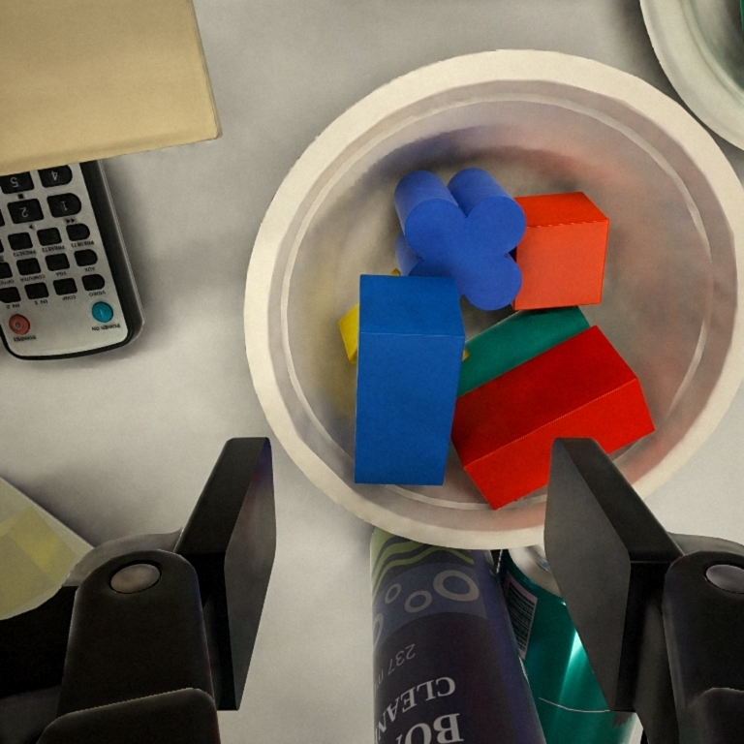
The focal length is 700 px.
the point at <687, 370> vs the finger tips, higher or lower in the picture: higher
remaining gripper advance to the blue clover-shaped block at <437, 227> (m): 0.10
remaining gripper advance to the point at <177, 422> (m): 0.16
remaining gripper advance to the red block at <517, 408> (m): 0.10
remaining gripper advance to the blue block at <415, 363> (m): 0.08
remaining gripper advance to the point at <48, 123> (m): 0.02
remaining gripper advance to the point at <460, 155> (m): 0.15
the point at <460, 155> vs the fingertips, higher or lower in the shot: higher
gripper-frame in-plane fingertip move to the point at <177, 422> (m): 0.09 left; 0.05 down
